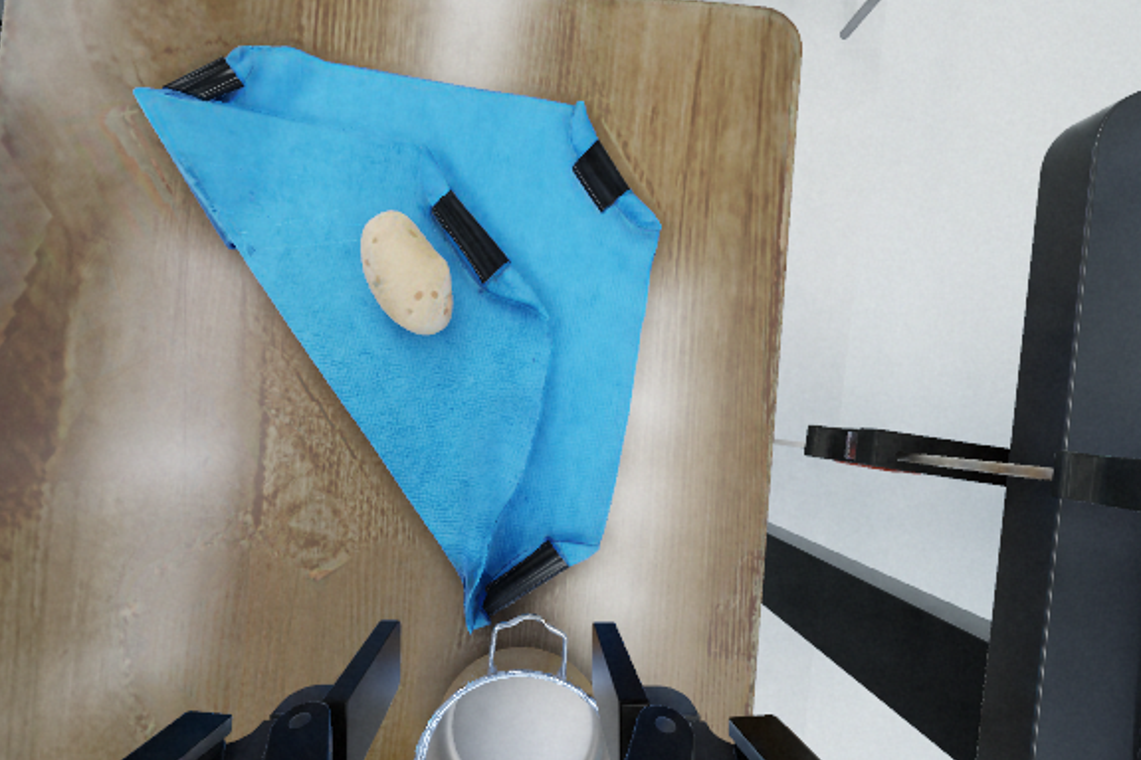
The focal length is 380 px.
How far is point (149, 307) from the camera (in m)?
0.211
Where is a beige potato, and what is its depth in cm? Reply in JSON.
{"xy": [426, 309], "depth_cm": 17.5}
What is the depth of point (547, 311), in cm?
20.9
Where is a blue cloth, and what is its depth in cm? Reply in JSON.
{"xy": [292, 135], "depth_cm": 20.6}
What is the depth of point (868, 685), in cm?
28.1
